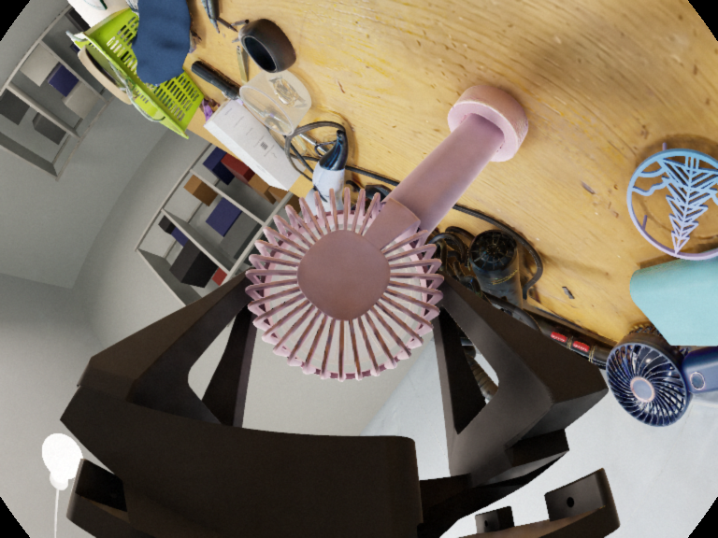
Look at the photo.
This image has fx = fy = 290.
Find the depth of the pink handle cover located at column 427, row 192. (Unit: mm)
About 111mm
camera to the clear plastic cup located at column 284, row 91 distance pls
(Unit: mm)
About 212mm
Give me the range from the camera to the spot at pixel column 251, row 320. (Unit: mm)
About 105mm
Looking at this photo, what's the depth of the pink handheld fan located at column 357, row 264 in mm?
About 93mm
Where along the depth axis is the spot at pixel column 610, row 182, counting from the camera in mm?
About 112mm
Is it the spot at pixel column 583, row 126 or the navy handheld fan located at column 655, row 362 that's farther from the camera?
The navy handheld fan located at column 655, row 362
Compare the depth of the green plastic basket located at column 176, row 120 and the spot at pixel column 685, row 313. Which is farther?
The green plastic basket located at column 176, row 120
